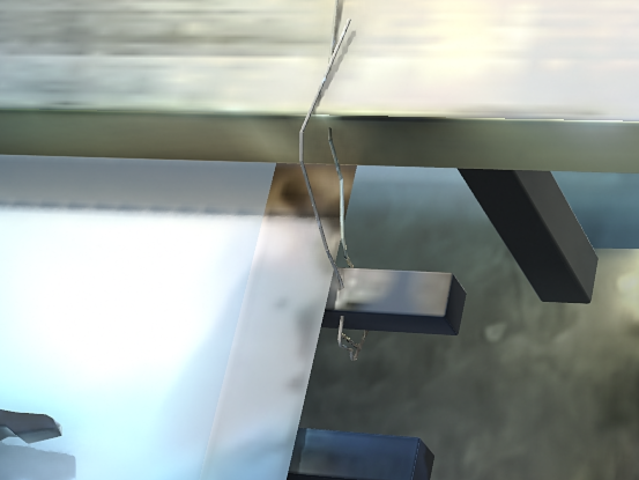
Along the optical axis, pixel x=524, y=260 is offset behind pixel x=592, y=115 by 56 centimetres.
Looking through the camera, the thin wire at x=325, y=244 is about 58 centimetres away.
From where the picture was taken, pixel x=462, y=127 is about 56 centimetres away.
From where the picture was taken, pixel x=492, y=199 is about 105 centimetres away.
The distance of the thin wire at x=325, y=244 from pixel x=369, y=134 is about 3 centimetres.
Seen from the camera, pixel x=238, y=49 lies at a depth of 60 centimetres.
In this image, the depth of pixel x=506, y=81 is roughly 56 centimetres.
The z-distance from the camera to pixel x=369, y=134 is 58 centimetres.
